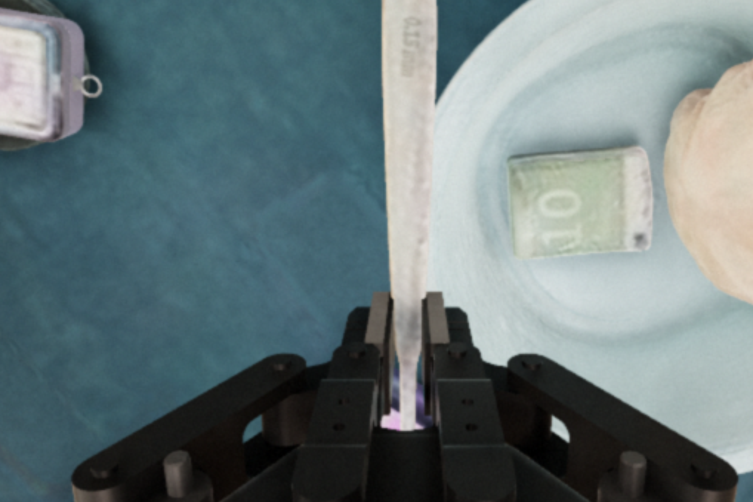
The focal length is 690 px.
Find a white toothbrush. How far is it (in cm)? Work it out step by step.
Pixel: (403, 202)
Edges: (386, 195), (430, 195)
Size in pixels = 430 − 386 = 44 px
True size ≈ 1.3 cm
Distance = focal length × true size / size in pixels = 690 × 1.3 / 44 = 20.4 cm
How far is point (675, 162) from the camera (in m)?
0.342
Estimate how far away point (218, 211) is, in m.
0.408
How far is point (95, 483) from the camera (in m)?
0.129
